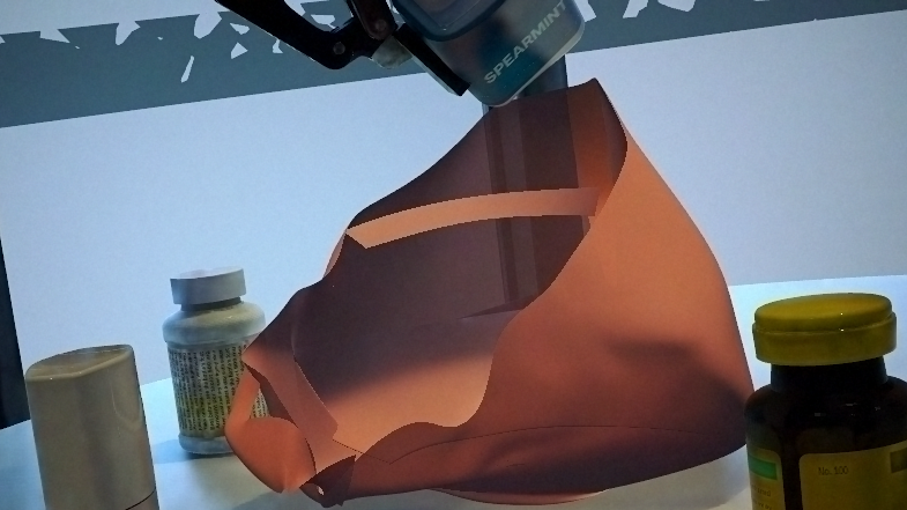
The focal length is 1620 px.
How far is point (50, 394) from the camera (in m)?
0.456
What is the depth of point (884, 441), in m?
0.443
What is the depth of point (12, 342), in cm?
146.0
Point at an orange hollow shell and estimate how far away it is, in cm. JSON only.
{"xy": [554, 387], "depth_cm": 62.5}
